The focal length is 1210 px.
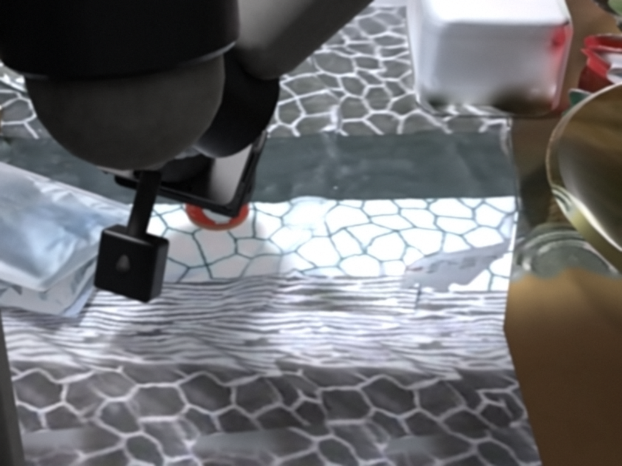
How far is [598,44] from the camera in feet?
3.516

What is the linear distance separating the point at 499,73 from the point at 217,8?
0.625 m

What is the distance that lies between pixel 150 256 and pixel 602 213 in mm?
358

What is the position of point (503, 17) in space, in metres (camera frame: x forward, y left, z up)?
(1.022, -0.163, 0.183)

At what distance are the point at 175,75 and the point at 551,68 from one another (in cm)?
64.6

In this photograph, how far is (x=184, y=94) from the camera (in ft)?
1.509

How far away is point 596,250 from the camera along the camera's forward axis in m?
0.830

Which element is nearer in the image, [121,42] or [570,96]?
[121,42]

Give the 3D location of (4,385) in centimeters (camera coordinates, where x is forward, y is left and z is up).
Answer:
(58.6, 14.9, -7.4)

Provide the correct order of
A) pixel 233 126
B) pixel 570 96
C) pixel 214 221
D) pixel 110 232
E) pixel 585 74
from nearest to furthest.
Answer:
pixel 233 126 < pixel 110 232 < pixel 214 221 < pixel 570 96 < pixel 585 74

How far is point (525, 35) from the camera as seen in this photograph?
1.022 metres

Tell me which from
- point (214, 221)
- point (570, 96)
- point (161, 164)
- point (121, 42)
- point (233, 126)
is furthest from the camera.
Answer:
point (570, 96)

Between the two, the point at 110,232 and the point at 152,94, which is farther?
the point at 110,232

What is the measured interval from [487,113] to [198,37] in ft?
2.157

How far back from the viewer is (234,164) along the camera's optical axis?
0.791m

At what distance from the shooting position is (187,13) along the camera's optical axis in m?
0.441

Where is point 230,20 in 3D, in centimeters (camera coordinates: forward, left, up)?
(46.3, 3.1, 8.2)

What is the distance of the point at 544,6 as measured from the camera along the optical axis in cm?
104.1

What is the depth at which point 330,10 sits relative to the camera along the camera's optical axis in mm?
608

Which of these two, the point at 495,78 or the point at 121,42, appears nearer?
the point at 121,42

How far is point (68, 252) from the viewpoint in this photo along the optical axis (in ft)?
2.784

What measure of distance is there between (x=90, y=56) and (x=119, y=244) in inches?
13.76

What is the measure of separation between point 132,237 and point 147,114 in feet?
1.069
